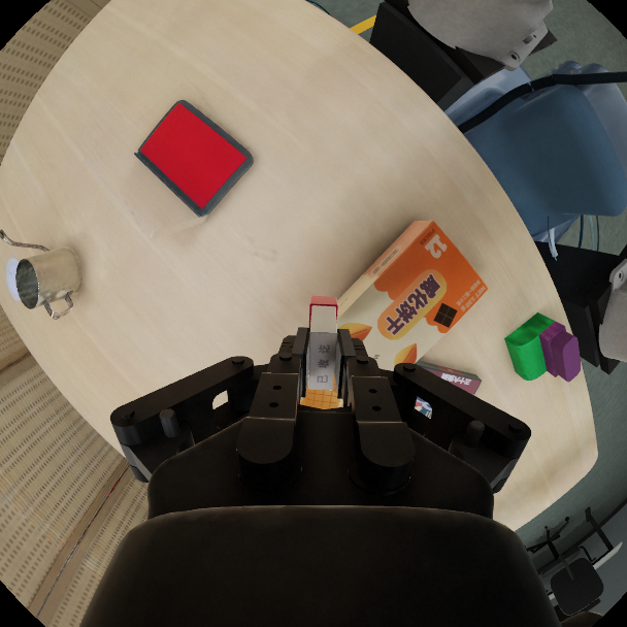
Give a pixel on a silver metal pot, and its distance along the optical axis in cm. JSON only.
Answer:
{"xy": [48, 279], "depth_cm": 23.7}

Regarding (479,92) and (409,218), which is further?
(479,92)

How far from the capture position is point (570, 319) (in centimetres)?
34.2

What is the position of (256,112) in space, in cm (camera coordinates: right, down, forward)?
(-6.0, -20.8, 24.1)

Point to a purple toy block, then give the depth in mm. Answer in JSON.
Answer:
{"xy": [555, 358], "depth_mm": 243}

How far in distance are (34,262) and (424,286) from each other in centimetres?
42.8

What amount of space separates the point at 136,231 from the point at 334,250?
0.231 metres

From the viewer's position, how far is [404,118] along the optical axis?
0.779ft

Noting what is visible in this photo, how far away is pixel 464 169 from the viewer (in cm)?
25.0

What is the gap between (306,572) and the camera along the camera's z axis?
0.016 meters

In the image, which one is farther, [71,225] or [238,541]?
[71,225]

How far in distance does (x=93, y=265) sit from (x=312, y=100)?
0.332 metres

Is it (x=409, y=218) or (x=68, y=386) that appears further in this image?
(x=68, y=386)

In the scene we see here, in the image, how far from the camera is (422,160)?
0.821ft

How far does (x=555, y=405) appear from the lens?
0.335 meters

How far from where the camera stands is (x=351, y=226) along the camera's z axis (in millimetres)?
275

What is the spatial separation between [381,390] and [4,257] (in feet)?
2.071

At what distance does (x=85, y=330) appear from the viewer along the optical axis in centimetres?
32.1

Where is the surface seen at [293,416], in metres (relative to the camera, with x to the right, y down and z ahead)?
(-0.005, 0.026, 0.069)
